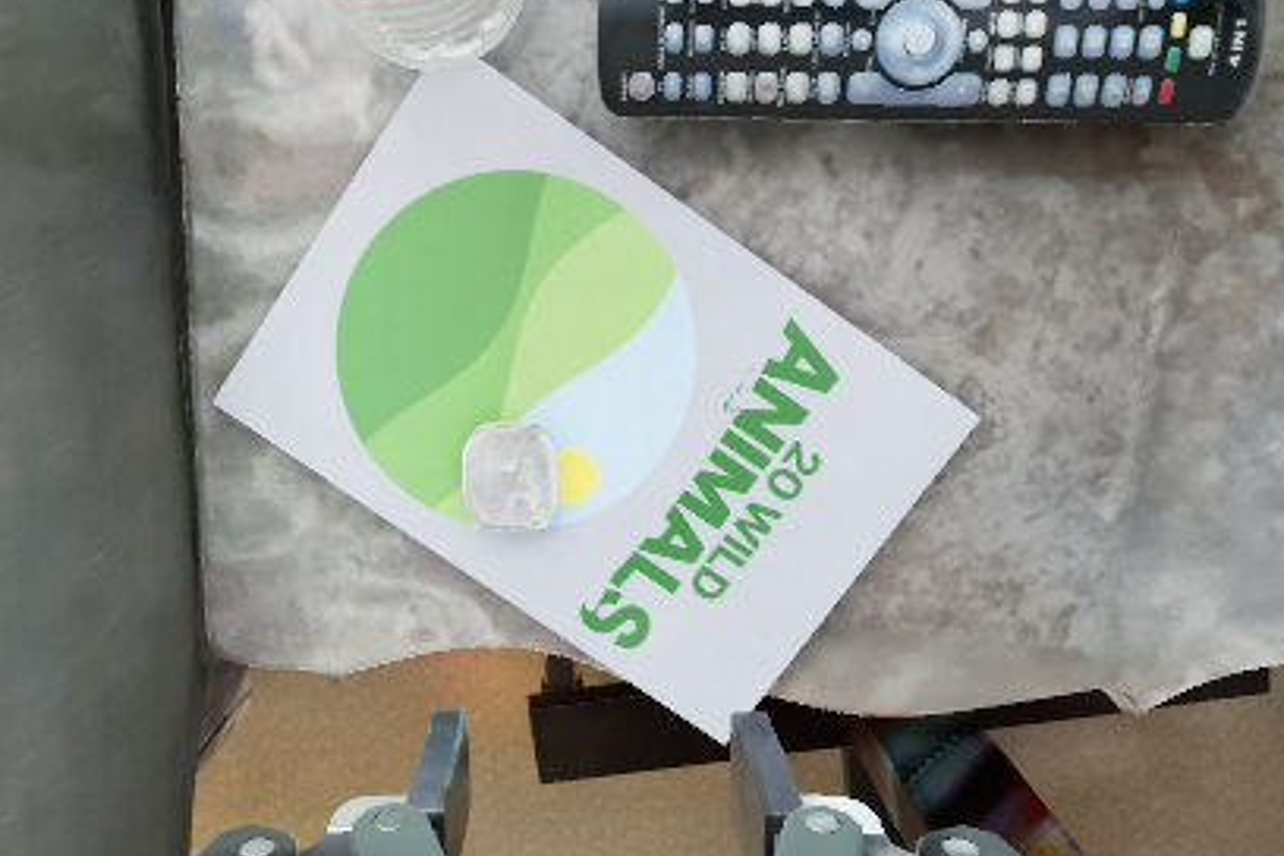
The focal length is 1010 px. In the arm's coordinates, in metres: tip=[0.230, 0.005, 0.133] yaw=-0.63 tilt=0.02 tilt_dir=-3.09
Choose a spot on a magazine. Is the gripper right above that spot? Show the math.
Magazine: at (681, 527)
Where the gripper would land: (595, 516)
Gap right in the picture ~ 0.031 m
Gap up in the picture ~ -0.003 m
Picture right, in the arm's axes = (cos(yaw), sin(yaw)) = (cos(-0.63), sin(-0.63)) = (0.808, -0.589)
Picture up, in the arm's axes = (-sin(yaw), cos(yaw)) = (0.589, 0.808)
Move = gap right * picture right + gap up * picture up = 0.031 * (0.808, -0.589) + (-0.003) * (0.589, 0.808) = (0.023, -0.021) m
New position = tip + move = (0.230, 0.005) + (0.023, -0.021) = (0.253, -0.016) m
Length of the move = sqrt(0.023**2 + (-0.021)**2) = 0.031 m
Lined up (within 0.02 m)? 0.031 >= 0.02, so no
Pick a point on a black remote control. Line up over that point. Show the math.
Black remote control: at (914, 26)
Where the gripper would land: (595, 516)
Gap right in the picture ~ 0.096 m
Gap up in the picture ~ 0.164 m
Picture right, in the arm's axes = (cos(yaw), sin(yaw)) = (cos(-0.63), sin(-0.63)) = (0.808, -0.589)
Picture up, in the arm's axes = (-sin(yaw), cos(yaw)) = (0.589, 0.808)
Move = gap right * picture right + gap up * picture up = 0.096 * (0.808, -0.589) + 0.164 * (0.589, 0.808) = (0.174, 0.076) m
New position = tip + move = (0.230, 0.005) + (0.174, 0.076) = (0.404, 0.081) m
Length of the move = sqrt(0.174**2 + 0.076**2) = 0.190 m
Lined up before the move (within 0.02 m)? 0.190 >= 0.02, so no
